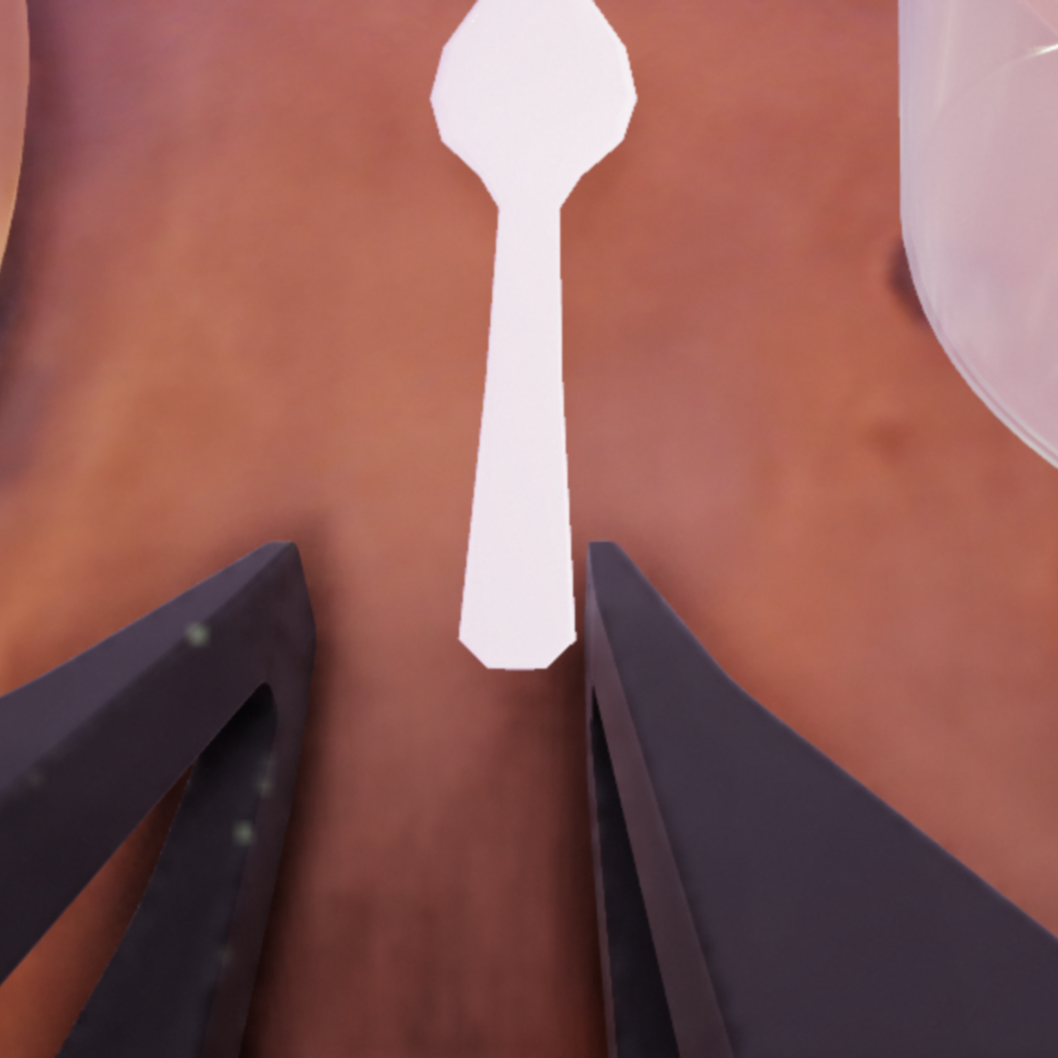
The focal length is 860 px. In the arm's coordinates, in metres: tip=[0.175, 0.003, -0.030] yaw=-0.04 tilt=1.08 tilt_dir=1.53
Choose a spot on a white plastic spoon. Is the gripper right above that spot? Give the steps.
White plastic spoon: pixel (546, 101)
Going straight down, the gripper lands at: (453, 607)
Offset right in the picture ≈ 0.011 m
Offset up in the picture ≈ 0.075 m
Picture right, in the arm's axes = (cos(yaw), sin(yaw)) = (cos(-0.04), sin(-0.04)) = (0.999, -0.040)
Picture up, in the arm's axes = (-sin(yaw), cos(yaw)) = (0.040, 0.999)
Move = offset right × picture right + offset up × picture up = 0.011 × (0.999, -0.040) + 0.075 × (0.040, 0.999) = (0.014, 0.074) m
Target = tip + move = (0.175, 0.003) + (0.014, 0.074) = (0.189, 0.077) m
Distance to move = √(0.014² + 0.074²) = 0.075 m
Lined up (within 0.02 m)? 0.075 ≥ 0.02, so no
